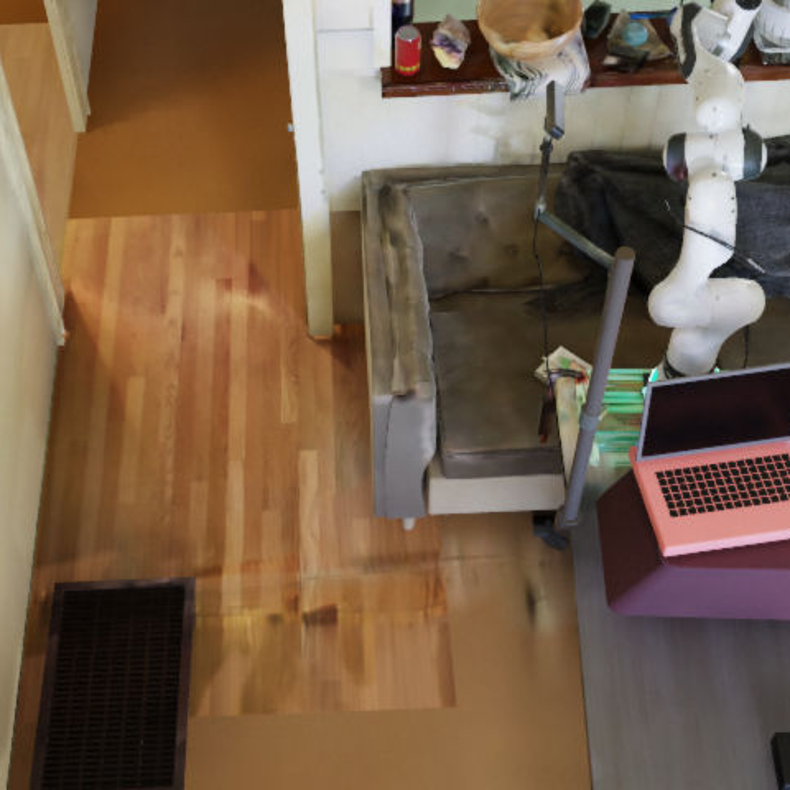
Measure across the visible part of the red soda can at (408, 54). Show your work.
Physical span ≈ 12.7 cm
Edge pixels: (408, 26), (408, 75)
Span in pixels = 75 - 26 = 49 px
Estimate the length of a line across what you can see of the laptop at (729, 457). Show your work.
Physical span ≈ 36.6 cm
Edge pixels: (718, 372), (742, 544)
Span in pixels = sqrt((742 - 718)^2 + (544 - 372)^2) = 174 px
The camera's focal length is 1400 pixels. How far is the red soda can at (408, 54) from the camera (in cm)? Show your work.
Distance = focal length * physical span / span in pixels = 1400 * 12.7 / 49 = 362.9 cm
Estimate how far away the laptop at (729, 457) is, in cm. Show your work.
Distance = focal length * physical span / span in pixels = 1400 * 36.6 / 174 = 294.5 cm
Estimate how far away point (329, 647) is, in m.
3.897
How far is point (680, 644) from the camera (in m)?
3.053
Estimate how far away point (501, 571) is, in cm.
402.0
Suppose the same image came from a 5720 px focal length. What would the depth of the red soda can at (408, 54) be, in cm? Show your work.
Distance = focal length * physical span / span in pixels = 5720 * 12.7 / 49 = 1482.5 cm
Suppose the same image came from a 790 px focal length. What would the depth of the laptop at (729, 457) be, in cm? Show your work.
Distance = focal length * physical span / span in pixels = 790 * 36.6 / 174 = 166.2 cm
